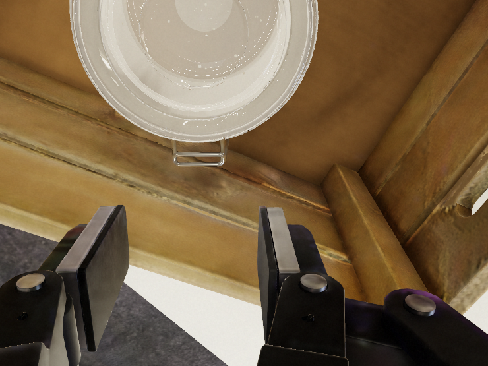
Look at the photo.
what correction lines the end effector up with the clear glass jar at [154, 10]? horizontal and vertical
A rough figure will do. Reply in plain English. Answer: 2cm to the left and 7cm up to line up with the clear glass jar at [154, 10].
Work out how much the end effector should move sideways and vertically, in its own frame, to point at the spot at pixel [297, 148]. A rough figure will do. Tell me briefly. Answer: Move 6cm to the right and 2cm down.
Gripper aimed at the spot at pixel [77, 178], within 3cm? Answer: No.
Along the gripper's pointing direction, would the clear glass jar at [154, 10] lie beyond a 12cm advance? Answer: No.
